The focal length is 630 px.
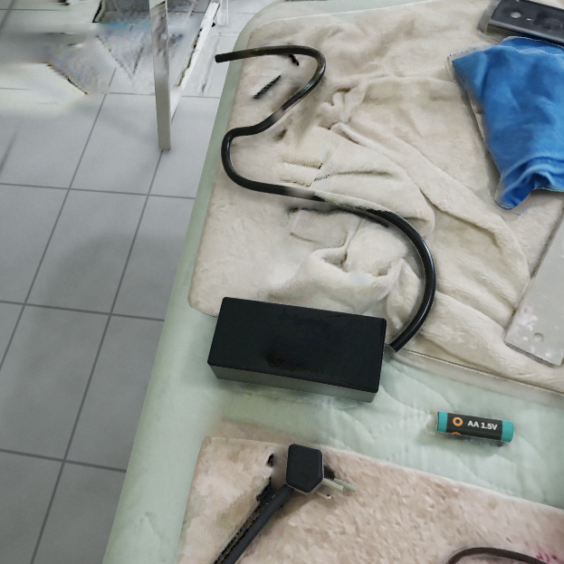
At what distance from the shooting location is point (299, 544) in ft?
1.364

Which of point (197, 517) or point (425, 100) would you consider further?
point (425, 100)

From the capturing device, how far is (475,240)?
500 mm

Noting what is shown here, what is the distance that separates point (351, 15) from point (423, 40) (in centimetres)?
8.2

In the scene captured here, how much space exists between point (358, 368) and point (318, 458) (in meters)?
0.066

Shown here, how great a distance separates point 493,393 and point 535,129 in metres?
0.218

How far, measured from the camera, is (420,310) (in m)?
0.469

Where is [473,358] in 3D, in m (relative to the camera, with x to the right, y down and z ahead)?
(0.136, 0.054, 0.457)

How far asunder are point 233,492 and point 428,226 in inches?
9.84

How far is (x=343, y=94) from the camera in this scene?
56.8cm

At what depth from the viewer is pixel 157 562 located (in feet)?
1.388

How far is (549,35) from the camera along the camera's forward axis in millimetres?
577

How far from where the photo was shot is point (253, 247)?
52.5 centimetres

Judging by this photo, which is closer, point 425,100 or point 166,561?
point 166,561

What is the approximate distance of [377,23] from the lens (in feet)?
2.060

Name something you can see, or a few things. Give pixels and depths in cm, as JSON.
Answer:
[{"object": "blue cloth", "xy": [532, 106], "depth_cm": 52.6}, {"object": "black charger block", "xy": [347, 354], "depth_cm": 44.1}, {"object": "steel try square", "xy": [554, 326], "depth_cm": 45.8}, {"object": "dark cord", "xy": [485, 550], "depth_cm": 39.7}]

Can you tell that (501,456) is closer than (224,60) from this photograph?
Yes

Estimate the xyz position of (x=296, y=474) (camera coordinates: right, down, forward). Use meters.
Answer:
(0.009, 0.127, 0.419)
